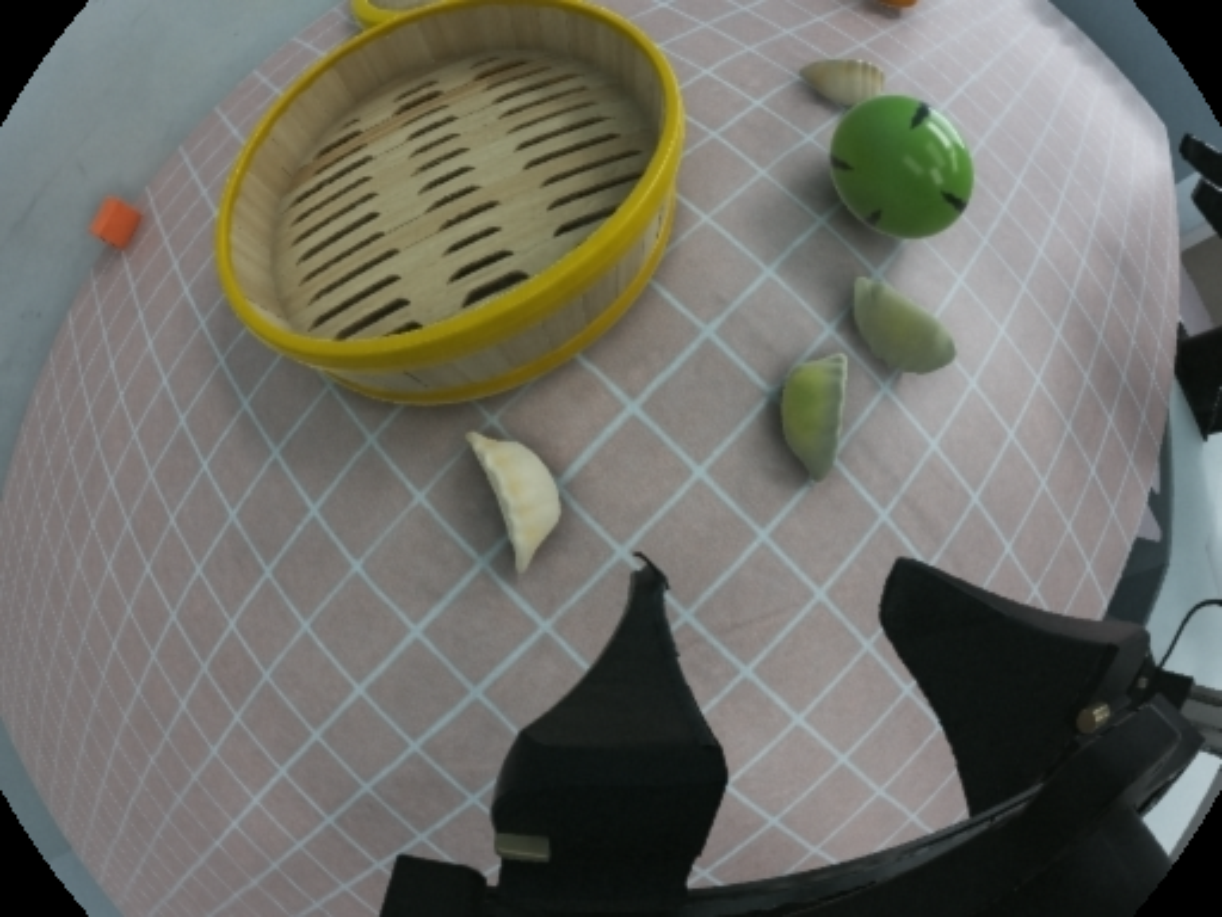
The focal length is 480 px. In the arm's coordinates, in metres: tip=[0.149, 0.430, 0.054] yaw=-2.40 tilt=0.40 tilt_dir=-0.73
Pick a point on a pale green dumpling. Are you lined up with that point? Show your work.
Pale green dumpling: pixel (800, 428)
Where the gripper would land: (720, 560)
Gap right in the image ≈ 0.031 m
Gap up in the image ≈ 0.054 m
Image right, in the arm's axes = (cos(yaw), sin(yaw)) = (cos(-2.40), sin(-2.40)) = (-0.737, -0.675)
Image up, in the arm's axes = (-sin(yaw), cos(yaw)) = (0.675, -0.737)
Move = gap right × image right + gap up × image up = 0.031 × (-0.737, -0.675) + 0.054 × (0.675, -0.737) = (0.014, -0.061) m
New position = tip + move = (0.149, 0.430) + (0.014, -0.061) = (0.163, 0.369) m
Distance to move = √(0.014² + (-0.061)²) = 0.063 m
Lined up (within 0.02 m)? 0.063 ≥ 0.02, so no
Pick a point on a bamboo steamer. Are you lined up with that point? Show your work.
Bamboo steamer: pixel (330, 99)
Where the gripper would land: (720, 560)
Gap right in the image ≈ -0.207 m
Gap up in the image ≈ 0.239 m
Image right, in the arm's axes = (cos(yaw), sin(yaw)) = (cos(-2.40), sin(-2.40)) = (-0.737, -0.675)
Image up, in the arm's axes = (-sin(yaw), cos(yaw)) = (0.675, -0.737)
Move = gap right × image right + gap up × image up = -0.207 × (-0.737, -0.675) + 0.239 × (0.675, -0.737) = (0.314, -0.036) m
New position = tip + move = (0.149, 0.430) + (0.314, -0.036) = (0.463, 0.394) m
Distance to move = √(0.314² + (-0.036)²) = 0.316 m
Lined up (within 0.02 m)? 0.316 ≥ 0.02, so no
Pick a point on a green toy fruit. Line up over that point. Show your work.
Green toy fruit: pixel (932, 173)
Where the gripper would land: (720, 560)
Gap right in the image ≈ 0.088 m
Gap up in the image ≈ 0.161 m
Image right, in the arm's axes = (cos(yaw), sin(yaw)) = (cos(-2.40), sin(-2.40)) = (-0.737, -0.675)
Image up, in the arm's axes = (-sin(yaw), cos(yaw)) = (0.675, -0.737)
Move = gap right × image right + gap up × image up = 0.088 × (-0.737, -0.675) + 0.161 × (0.675, -0.737) = (0.044, -0.178) m
New position = tip + move = (0.149, 0.430) + (0.044, -0.178) = (0.193, 0.252) m
Distance to move = √(0.044² + (-0.178)²) = 0.183 m
Already lined up (within 0.02 m)? 0.183 ≥ 0.02, so no
